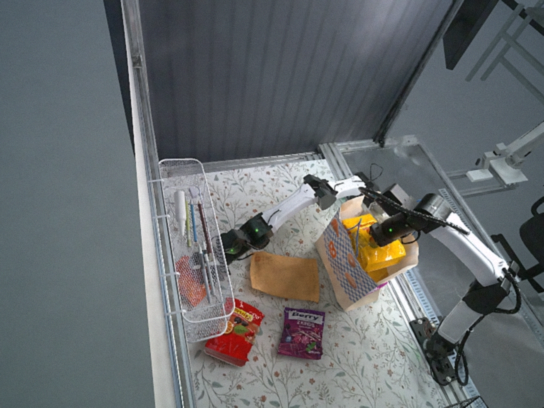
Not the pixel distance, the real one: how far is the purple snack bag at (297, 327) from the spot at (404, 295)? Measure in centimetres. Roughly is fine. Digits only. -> 43
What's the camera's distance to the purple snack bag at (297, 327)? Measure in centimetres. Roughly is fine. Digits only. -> 111
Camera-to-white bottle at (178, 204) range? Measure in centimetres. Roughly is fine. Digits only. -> 88
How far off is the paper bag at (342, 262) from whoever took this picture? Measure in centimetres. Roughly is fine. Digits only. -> 109
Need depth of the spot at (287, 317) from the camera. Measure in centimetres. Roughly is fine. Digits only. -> 113
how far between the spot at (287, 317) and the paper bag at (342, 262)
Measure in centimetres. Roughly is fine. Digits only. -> 25
